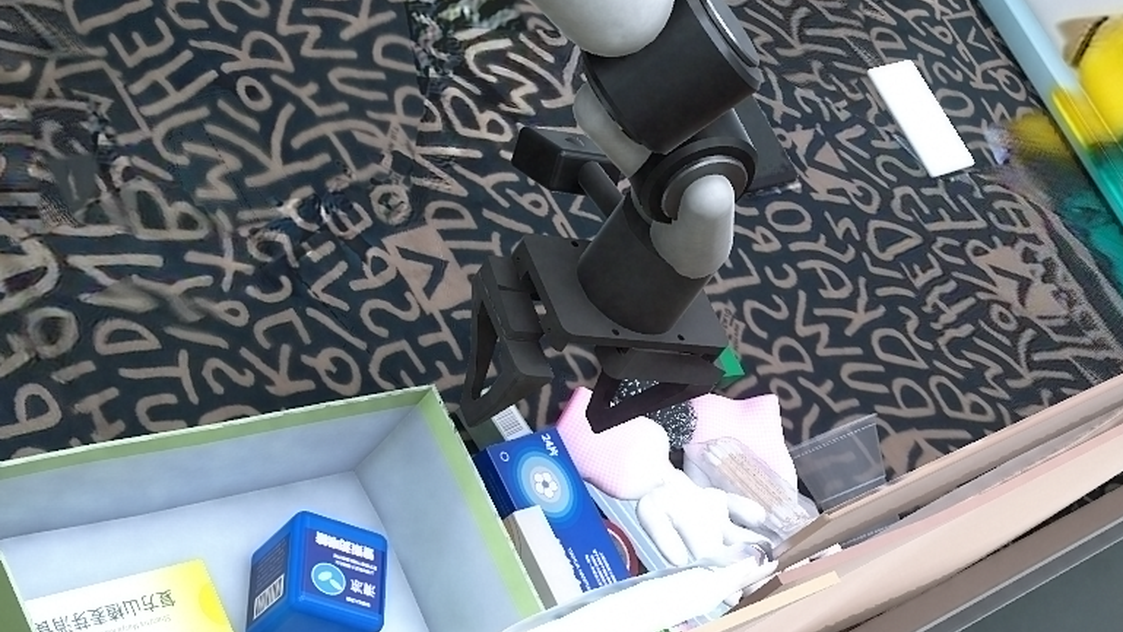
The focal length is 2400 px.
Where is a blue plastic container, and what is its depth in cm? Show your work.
Position in the image: (323, 616)
Edge pixels: (249, 583), (385, 595)
Size in pixels = sqrt((385 - 249)**2 + (595 - 583)**2) = 137 px
Physical size ~ 7.0 cm
Distance = focal length * physical size / size in pixels = 2400 * 7.0 / 137 = 122.6 cm
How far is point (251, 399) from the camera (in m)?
1.273
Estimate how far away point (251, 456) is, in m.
1.196
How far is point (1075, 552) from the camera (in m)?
1.654
